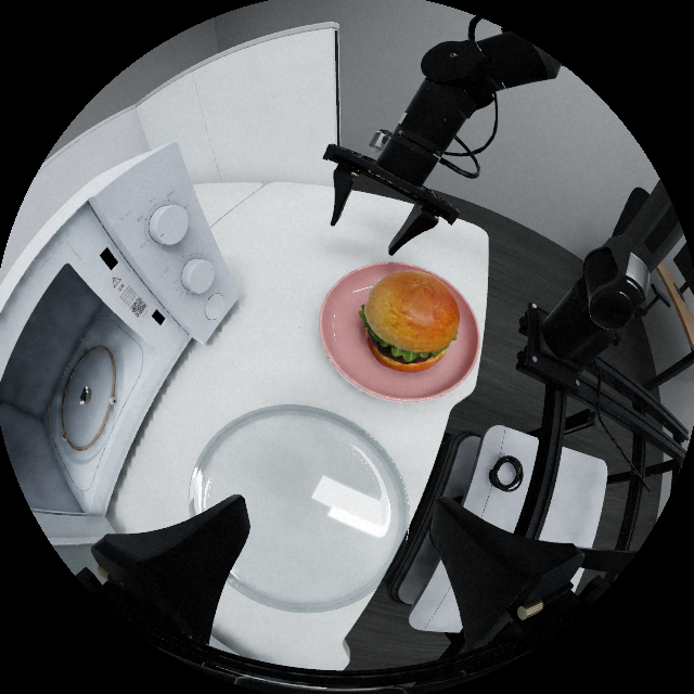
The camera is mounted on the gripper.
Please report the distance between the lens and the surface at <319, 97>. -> approximately 33.2 centimetres
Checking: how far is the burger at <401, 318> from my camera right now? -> approximately 21.8 centimetres
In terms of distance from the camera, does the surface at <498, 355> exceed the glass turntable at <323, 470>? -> yes
